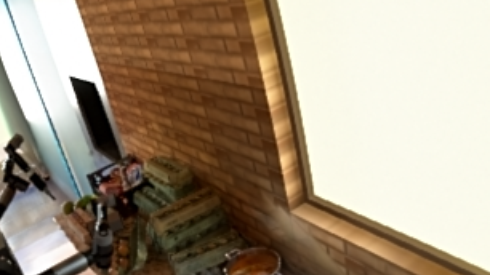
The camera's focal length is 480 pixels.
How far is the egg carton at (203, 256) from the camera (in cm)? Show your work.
Real size ≈ 28.8 cm
Edge pixels: (173, 269), (243, 241)
Apparent size = sqrt((243 - 173)^2 + (269 - 241)^2) = 75 px
Depth = focal length * real size / apparent size = 480 * 28.8 / 75 = 184.3 cm
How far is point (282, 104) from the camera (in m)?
1.384
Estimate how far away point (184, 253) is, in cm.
181.8
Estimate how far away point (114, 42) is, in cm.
217.6
